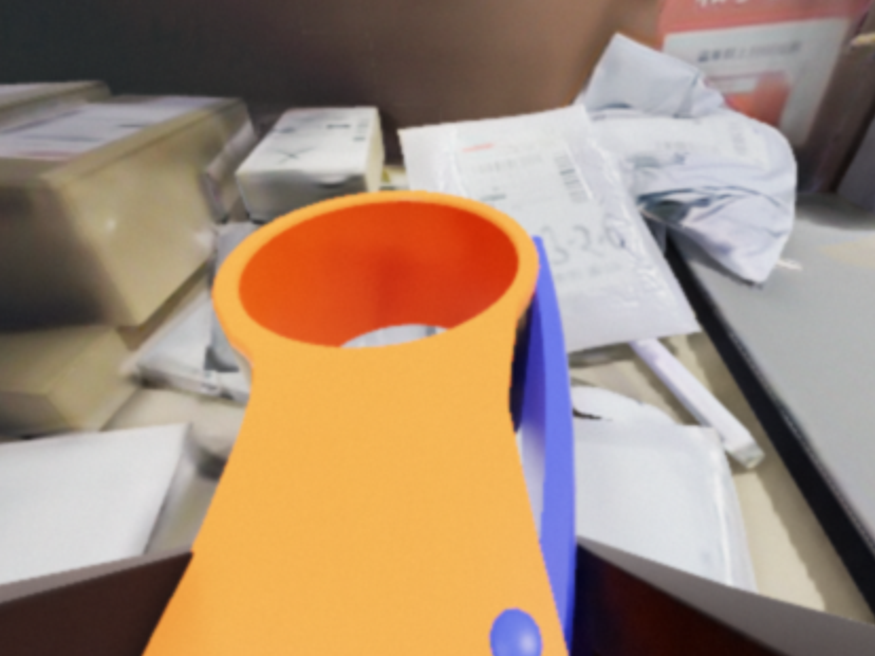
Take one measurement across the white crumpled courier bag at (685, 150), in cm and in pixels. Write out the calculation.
Actual size ~ 17.7 cm
Edges: (584, 86), (792, 219)
Size in the image = sqrt((792 - 584)**2 + (219 - 86)**2) = 247 px
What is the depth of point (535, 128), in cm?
29.6
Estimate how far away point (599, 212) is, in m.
0.264
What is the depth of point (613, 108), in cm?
34.3
